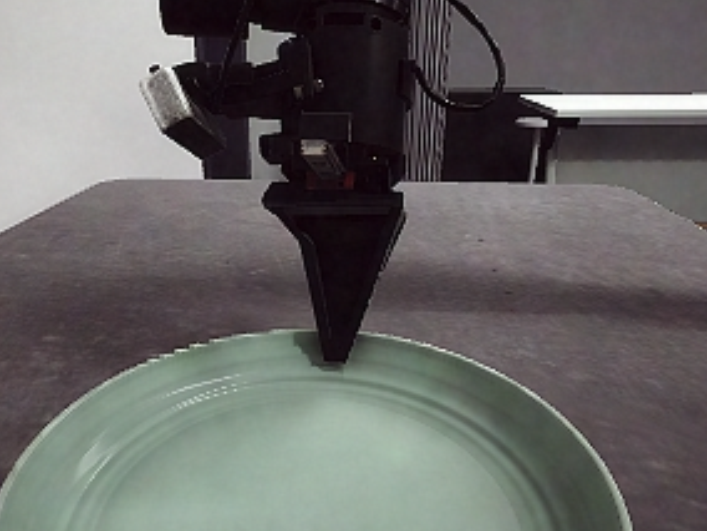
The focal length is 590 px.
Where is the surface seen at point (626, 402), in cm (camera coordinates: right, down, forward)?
(14.6, 7.7, 34.8)

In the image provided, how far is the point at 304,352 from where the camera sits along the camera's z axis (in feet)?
0.94

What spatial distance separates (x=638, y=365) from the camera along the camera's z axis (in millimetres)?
390

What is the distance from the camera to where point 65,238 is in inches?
23.92

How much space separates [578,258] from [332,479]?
0.43m

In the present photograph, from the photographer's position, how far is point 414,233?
2.138ft

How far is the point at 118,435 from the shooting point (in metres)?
0.23

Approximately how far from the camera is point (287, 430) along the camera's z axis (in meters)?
0.25

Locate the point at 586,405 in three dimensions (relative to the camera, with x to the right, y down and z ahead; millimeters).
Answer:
(123, 78, 343)

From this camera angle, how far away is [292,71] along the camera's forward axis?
0.875 feet

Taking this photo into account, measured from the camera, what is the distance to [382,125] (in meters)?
0.27

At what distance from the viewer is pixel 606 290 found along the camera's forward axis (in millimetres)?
509

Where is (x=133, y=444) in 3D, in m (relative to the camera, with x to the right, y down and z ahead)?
(-0.094, 0.075, 0.234)
